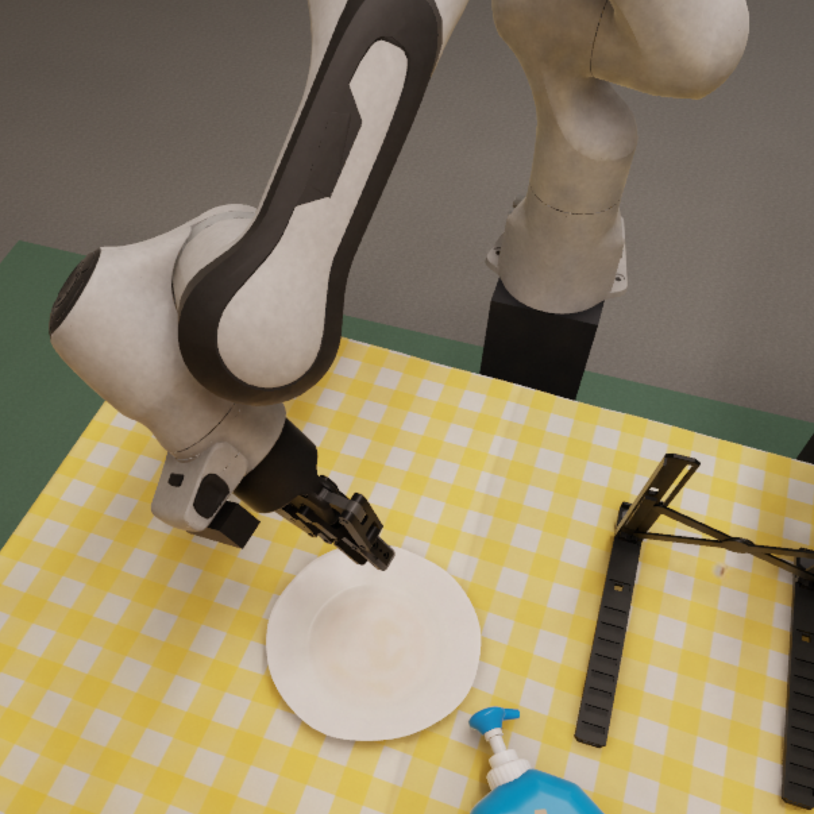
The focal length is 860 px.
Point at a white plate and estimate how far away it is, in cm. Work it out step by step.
Location: (380, 632)
Opposite edges: (266, 649), (480, 638)
Span in pixels = sqrt((480 - 266)**2 + (649 - 638)**2) = 214 px
Physical span ~ 20.6 cm
Distance from the camera = focal length * physical span / span in pixels = 860 * 20.6 / 214 = 82.8 cm
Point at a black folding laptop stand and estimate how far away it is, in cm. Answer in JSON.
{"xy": [598, 679], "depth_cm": 81.6}
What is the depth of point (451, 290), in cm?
214.6
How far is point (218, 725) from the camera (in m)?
0.798
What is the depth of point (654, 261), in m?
2.211
